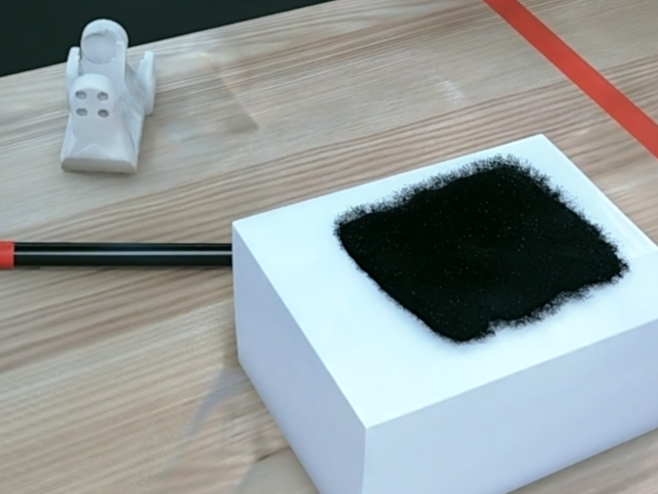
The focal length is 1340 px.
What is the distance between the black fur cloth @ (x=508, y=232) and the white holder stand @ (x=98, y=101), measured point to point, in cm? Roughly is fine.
approx. 21 cm
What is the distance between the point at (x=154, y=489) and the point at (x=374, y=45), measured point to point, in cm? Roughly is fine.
approx. 33 cm
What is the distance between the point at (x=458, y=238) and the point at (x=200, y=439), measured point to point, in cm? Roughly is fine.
approx. 13 cm
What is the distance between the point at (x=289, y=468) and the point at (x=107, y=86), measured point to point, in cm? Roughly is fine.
approx. 20 cm
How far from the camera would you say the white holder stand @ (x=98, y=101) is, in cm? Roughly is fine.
approx. 62 cm
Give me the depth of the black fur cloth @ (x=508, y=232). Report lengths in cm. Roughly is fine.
approx. 53 cm
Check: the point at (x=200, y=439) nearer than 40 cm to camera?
nope
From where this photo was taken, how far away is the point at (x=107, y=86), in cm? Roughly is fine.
approx. 62 cm
